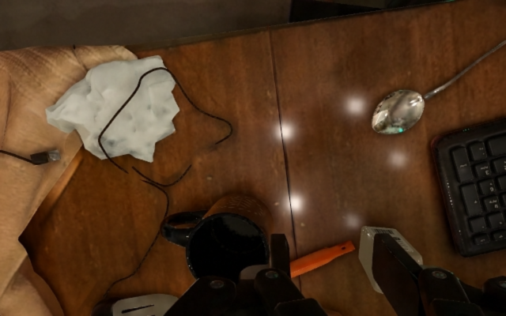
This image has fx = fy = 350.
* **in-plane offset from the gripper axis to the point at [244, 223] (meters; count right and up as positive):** [-0.051, -0.081]
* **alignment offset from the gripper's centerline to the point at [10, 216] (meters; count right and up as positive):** [-0.334, -0.071]
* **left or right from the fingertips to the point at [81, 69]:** left
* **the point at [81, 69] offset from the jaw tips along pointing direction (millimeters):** 279
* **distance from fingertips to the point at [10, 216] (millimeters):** 419
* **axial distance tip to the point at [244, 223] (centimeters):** 24.9
